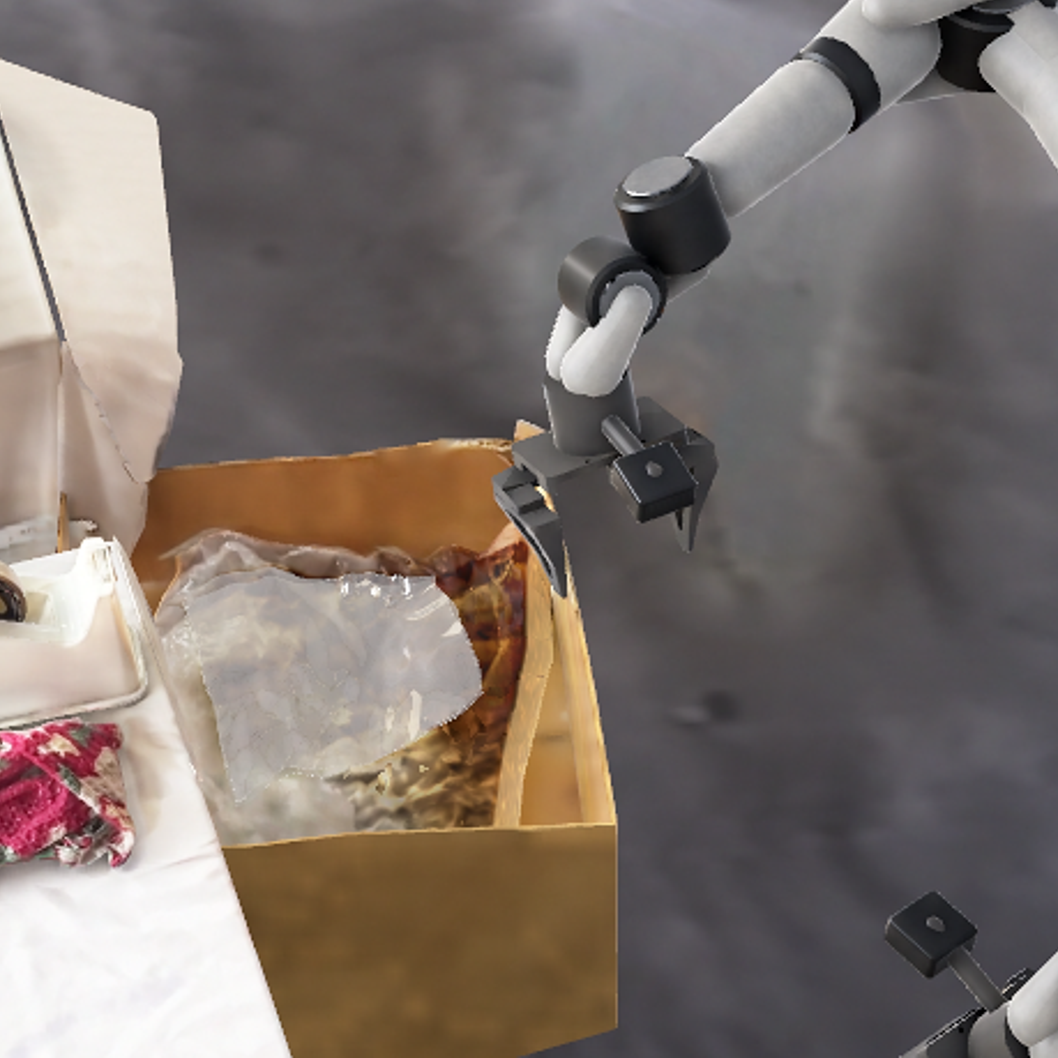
Operator: Grasp planning: width of the clear plastic packaging at (293, 662) in meters? No need to be exact.
Robot: 0.2
